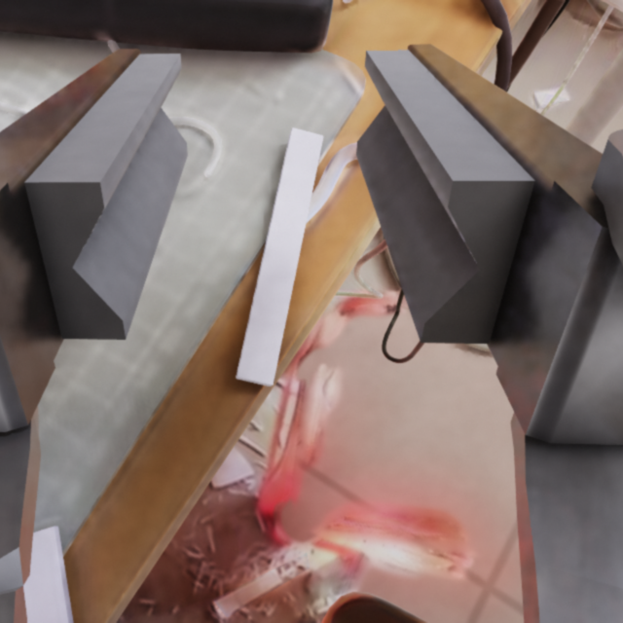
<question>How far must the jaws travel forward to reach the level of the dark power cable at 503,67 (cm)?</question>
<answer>about 7.3 cm</answer>
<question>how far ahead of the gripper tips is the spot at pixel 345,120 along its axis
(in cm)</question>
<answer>about 4.4 cm</answer>
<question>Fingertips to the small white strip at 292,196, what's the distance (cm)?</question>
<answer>about 3.6 cm</answer>
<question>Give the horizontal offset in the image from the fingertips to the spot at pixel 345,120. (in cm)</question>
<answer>right 2.0 cm</answer>
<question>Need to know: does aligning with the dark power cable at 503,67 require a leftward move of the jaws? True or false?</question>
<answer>false</answer>
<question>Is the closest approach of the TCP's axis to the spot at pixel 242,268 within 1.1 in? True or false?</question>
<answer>false</answer>
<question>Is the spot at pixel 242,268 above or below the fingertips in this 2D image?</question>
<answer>below</answer>
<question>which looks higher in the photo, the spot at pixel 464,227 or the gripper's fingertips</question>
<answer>the gripper's fingertips</answer>
